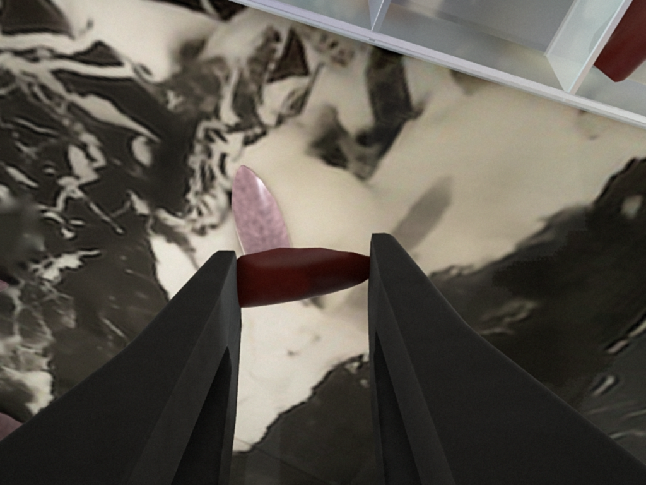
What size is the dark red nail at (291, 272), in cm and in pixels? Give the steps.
Real size ≈ 2.1 cm
Edge pixels: (236, 282), (370, 260)
Apparent size = √((370 − 236)² + (282 − 260)²) = 136 px
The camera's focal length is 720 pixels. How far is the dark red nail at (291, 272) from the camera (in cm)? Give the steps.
Depth = focal length × real size ÷ apparent size = 720 × 2.1 ÷ 136 = 11.1 cm
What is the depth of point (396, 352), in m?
0.078
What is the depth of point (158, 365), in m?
0.073
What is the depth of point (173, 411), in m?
0.070
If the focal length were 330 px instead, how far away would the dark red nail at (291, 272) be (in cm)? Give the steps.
Depth = focal length × real size ÷ apparent size = 330 × 2.1 ÷ 136 = 5.1 cm
